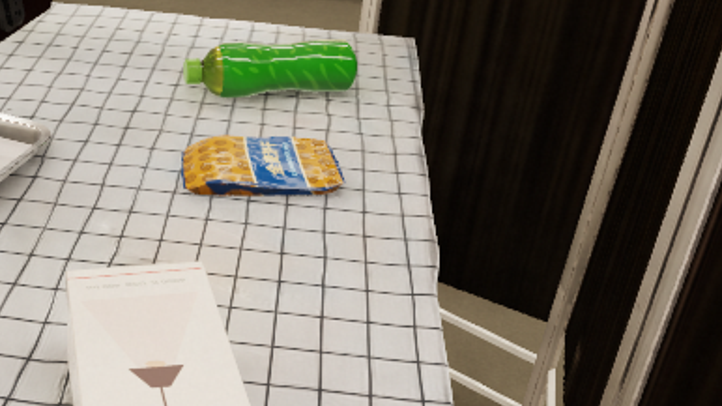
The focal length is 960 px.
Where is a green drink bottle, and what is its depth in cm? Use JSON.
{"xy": [328, 64], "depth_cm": 118.7}
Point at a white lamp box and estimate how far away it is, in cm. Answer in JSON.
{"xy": [158, 378], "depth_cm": 59.4}
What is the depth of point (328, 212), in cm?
95.9
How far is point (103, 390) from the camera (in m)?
0.581
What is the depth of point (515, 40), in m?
1.532
